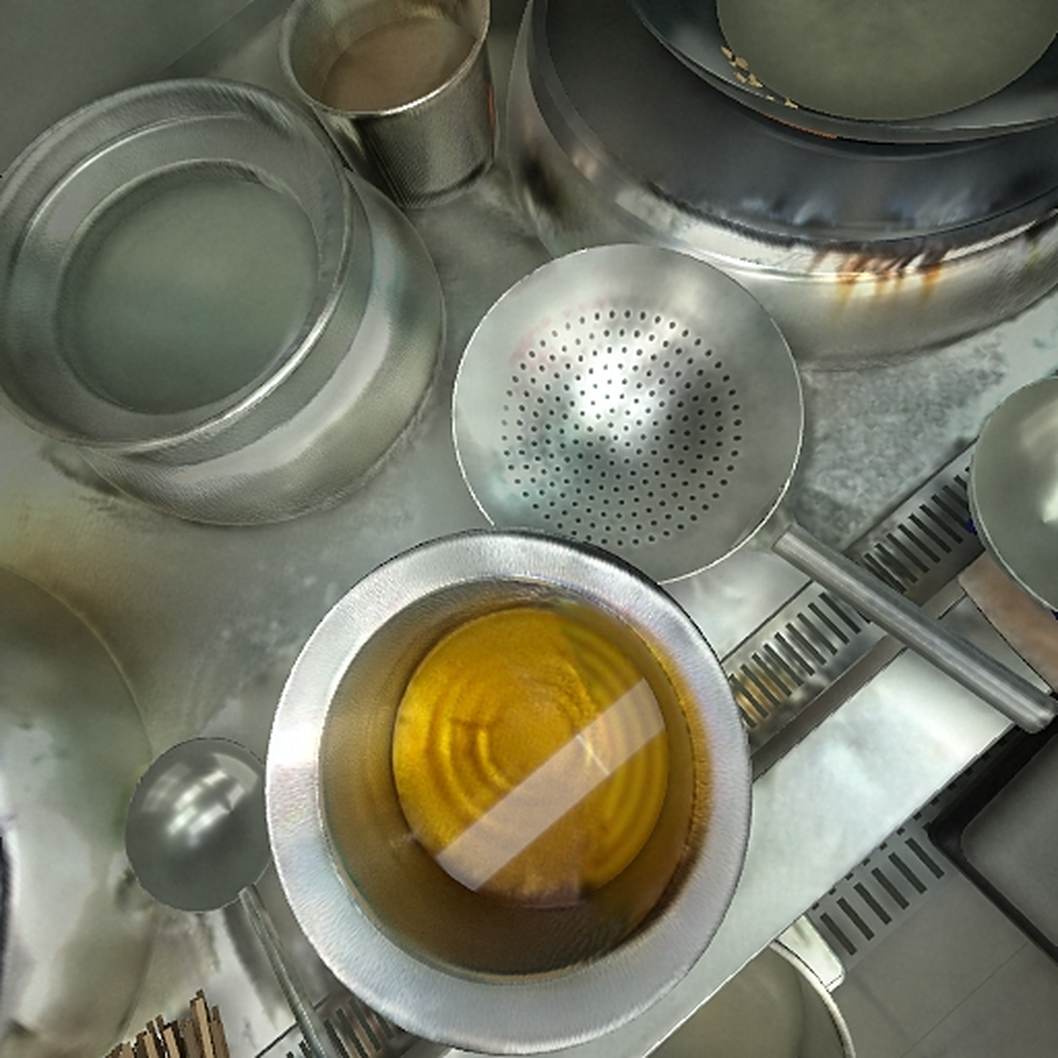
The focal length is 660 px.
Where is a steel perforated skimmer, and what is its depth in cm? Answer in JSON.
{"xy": [674, 472], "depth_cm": 55.6}
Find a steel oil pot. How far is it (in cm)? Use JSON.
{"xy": [594, 850], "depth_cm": 46.0}
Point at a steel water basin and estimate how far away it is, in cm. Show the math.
Location: (180, 313)
Edges: (223, 76), (223, 524)
Size in the image = 524 - 76 = 448 px
Real size: about 36.6 cm
Distance = focal length * real size / size in the image = 660 * 36.6 / 448 = 53.9 cm
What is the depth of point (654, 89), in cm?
49.6
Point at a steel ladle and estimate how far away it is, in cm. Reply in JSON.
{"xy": [197, 831], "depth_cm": 54.1}
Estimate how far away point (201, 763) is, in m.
0.542
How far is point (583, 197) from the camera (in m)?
0.556
